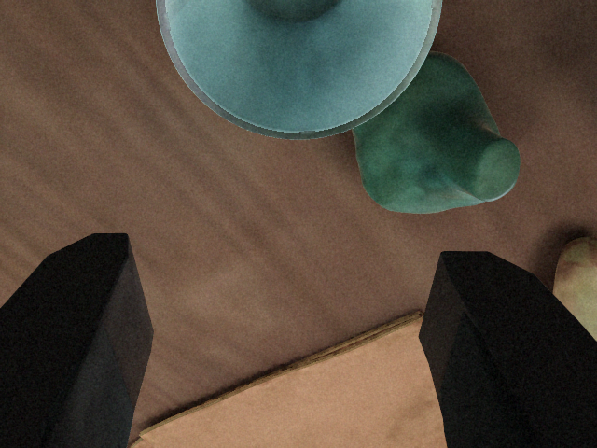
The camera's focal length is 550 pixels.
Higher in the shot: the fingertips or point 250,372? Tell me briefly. The fingertips are higher in the shot.
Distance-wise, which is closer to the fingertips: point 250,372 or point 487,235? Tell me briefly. The hand is nearer to either point 250,372 or point 487,235, and that one is point 487,235.
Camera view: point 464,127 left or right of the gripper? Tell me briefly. Horizontally, point 464,127 is offset from the gripper to the right.
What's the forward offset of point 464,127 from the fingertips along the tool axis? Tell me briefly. In the gripper's forward direction, the gap from the tips to point 464,127 measures 60 millimetres.
